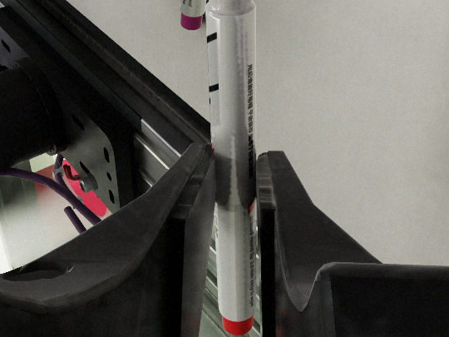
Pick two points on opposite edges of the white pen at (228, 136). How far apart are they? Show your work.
True span ≈ 1.0 cm
Edges: (211, 136), (255, 136)
Span in the image = 255 - 211 = 44 px
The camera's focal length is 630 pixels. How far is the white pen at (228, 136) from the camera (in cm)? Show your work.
Depth = focal length * true span / span in the image = 630 * 1.0 / 44 = 14.3 cm
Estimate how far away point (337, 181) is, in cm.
23.8
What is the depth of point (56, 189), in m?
0.40
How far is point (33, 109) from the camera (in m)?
0.41
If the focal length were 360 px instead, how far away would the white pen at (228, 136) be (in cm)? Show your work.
Depth = focal length * true span / span in the image = 360 * 1.0 / 44 = 8.2 cm
